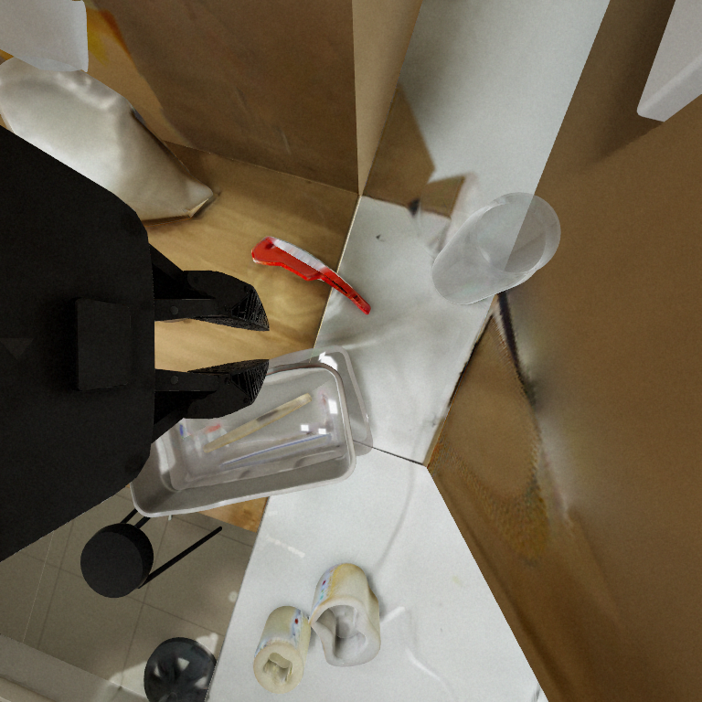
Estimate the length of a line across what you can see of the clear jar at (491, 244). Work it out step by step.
Real size ≈ 7.4 cm
Edge pixels: (472, 214), (517, 285)
Size in the image = √((517 - 472)² + (285 - 214)²) = 84 px
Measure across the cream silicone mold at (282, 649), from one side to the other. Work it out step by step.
Real size ≈ 6.1 cm
Edge pixels: (257, 644), (306, 654)
Size in the image = √((306 - 257)² + (654 - 644)²) = 50 px
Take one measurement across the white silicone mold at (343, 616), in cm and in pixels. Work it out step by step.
Real size ≈ 8.3 cm
Edge pixels: (314, 630), (378, 601)
Size in the image = √((378 - 314)² + (630 - 601)²) = 70 px
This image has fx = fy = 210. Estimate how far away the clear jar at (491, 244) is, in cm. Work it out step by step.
Distance from the camera = focal length · real size / size in the image = 210 · 7.4 / 84 = 18.5 cm
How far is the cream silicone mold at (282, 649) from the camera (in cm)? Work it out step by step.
Distance from the camera = focal length · real size / size in the image = 210 · 6.1 / 50 = 25.6 cm
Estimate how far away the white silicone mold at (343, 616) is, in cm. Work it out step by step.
Distance from the camera = focal length · real size / size in the image = 210 · 8.3 / 70 = 24.9 cm
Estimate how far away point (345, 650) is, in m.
0.257
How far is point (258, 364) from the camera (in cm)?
16.0
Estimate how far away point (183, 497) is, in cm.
25.0
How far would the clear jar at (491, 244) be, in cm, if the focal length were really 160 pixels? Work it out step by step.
Distance from the camera = focal length · real size / size in the image = 160 · 7.4 / 84 = 14.1 cm
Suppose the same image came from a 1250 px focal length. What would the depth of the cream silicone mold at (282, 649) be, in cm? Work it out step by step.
Distance from the camera = focal length · real size / size in the image = 1250 · 6.1 / 50 = 152.5 cm
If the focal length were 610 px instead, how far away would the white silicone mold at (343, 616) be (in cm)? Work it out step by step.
Distance from the camera = focal length · real size / size in the image = 610 · 8.3 / 70 = 72.3 cm
